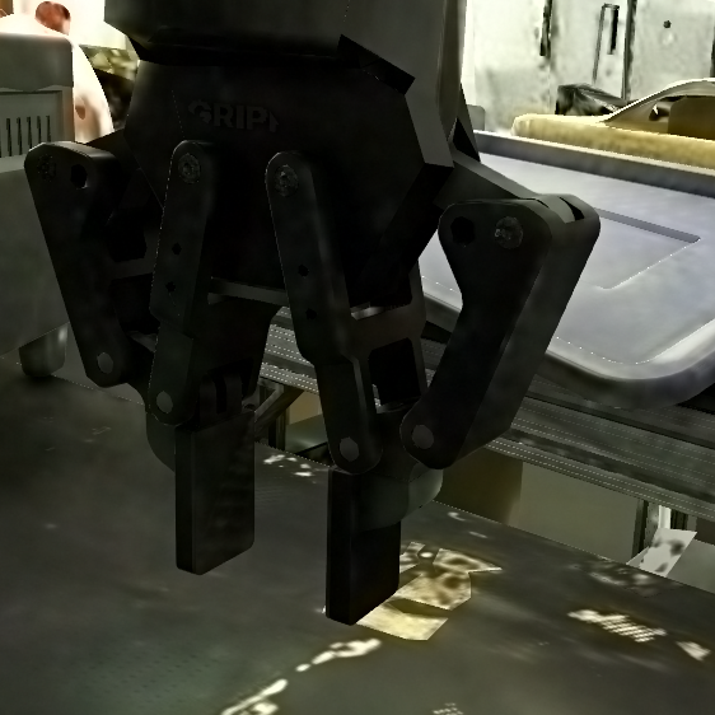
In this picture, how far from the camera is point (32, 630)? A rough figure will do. ~40 centimetres
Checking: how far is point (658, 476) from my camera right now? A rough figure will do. ~48 centimetres
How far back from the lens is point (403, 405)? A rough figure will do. ~23 centimetres
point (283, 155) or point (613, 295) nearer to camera point (283, 155)
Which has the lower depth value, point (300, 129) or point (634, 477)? point (300, 129)
